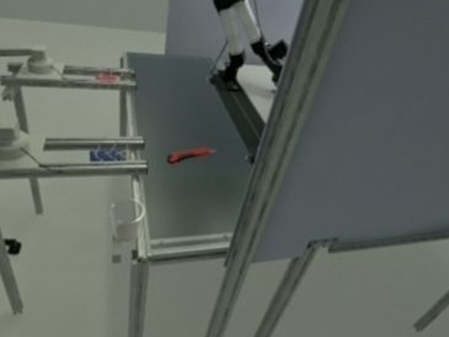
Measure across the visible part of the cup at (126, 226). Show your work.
Real span ≈ 10.0 cm
Edges: (126, 198), (126, 242)
Apparent span = 242 - 198 = 44 px
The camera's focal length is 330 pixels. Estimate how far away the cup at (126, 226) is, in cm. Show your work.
Depth = focal length · real span / apparent span = 330 · 10.0 / 44 = 75.0 cm
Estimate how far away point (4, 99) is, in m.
1.20
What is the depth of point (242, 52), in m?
1.50
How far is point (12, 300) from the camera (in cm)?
127.1
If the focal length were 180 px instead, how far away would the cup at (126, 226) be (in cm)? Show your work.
Depth = focal length · real span / apparent span = 180 · 10.0 / 44 = 40.9 cm
